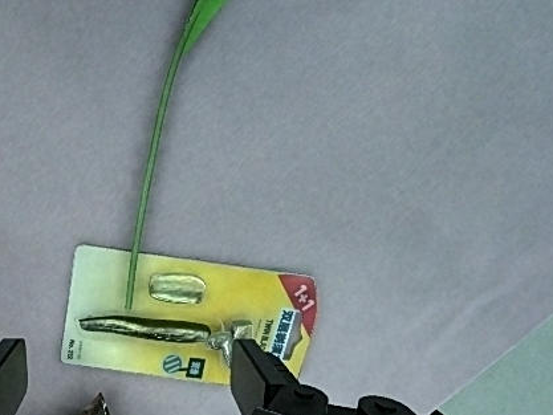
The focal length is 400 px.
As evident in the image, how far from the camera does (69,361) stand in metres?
0.257

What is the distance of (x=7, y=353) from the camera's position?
0.330ft

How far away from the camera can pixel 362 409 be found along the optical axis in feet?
0.337

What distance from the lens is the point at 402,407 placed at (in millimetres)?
107

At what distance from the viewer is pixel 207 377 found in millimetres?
295

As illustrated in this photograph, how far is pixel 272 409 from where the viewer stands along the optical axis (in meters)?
0.095

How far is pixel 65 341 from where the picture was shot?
256 mm
